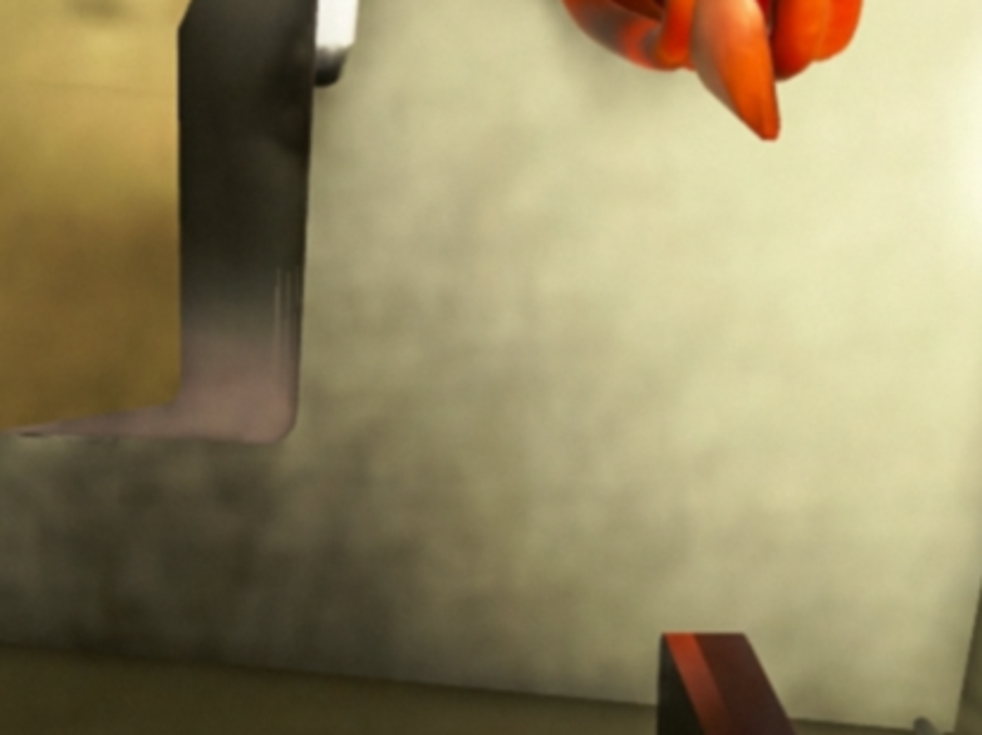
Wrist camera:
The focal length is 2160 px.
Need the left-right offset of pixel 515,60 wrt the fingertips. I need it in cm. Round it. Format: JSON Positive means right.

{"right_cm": 5}

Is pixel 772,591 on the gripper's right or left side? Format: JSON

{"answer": "right"}

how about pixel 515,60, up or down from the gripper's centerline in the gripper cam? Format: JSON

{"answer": "up"}

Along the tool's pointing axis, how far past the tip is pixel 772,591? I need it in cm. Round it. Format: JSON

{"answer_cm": 29}

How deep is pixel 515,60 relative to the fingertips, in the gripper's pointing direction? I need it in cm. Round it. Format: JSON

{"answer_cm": 29}

